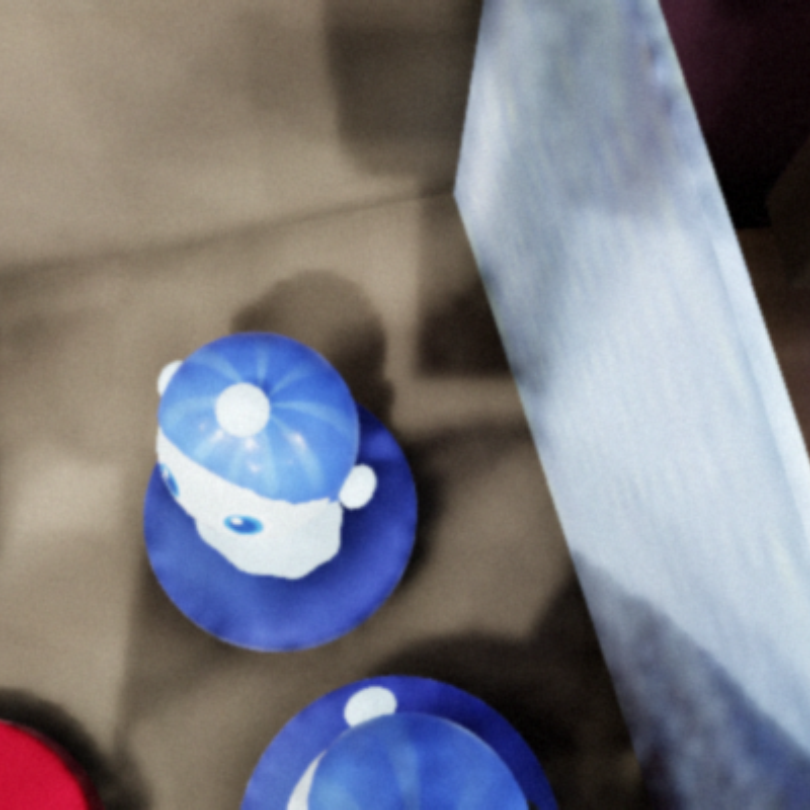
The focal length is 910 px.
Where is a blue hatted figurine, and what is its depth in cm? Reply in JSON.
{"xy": [318, 489], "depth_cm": 11.3}
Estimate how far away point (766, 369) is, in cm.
8.1
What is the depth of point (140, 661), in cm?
14.6
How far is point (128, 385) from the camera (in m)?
0.163
